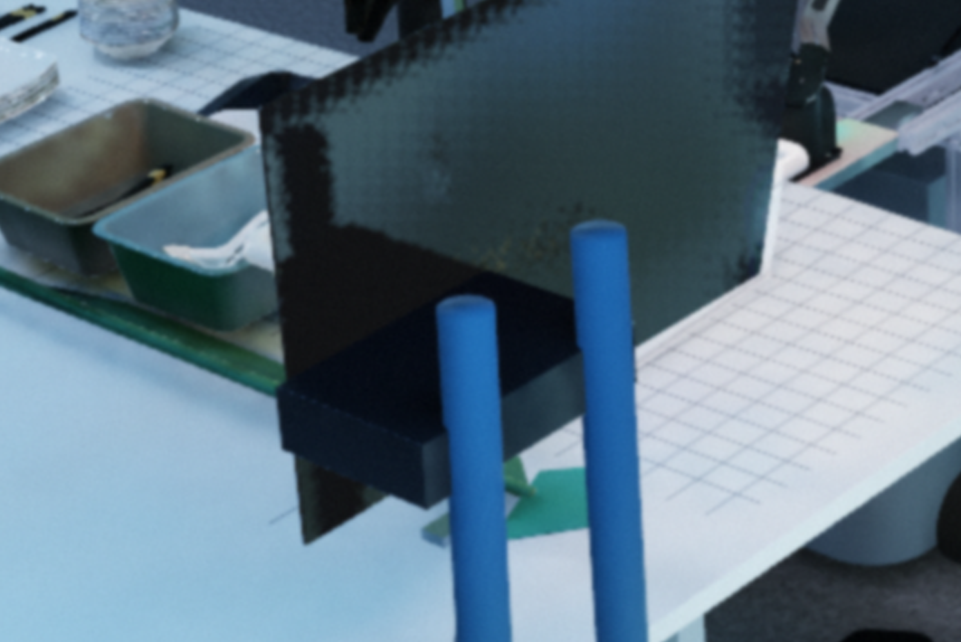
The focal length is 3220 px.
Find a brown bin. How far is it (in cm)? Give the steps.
Pixel: (52, 197)
Edge pixels: (2, 237), (242, 129)
Size in the image = √((242 - 2)² + (237 - 129)²) = 263 px
Actual size ≈ 31.5 cm
Distance = focal length · actual size / size in the image = 3220 · 31.5 / 263 = 385.7 cm
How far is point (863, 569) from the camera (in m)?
4.405
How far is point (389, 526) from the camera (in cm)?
319.0
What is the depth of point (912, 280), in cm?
354.1
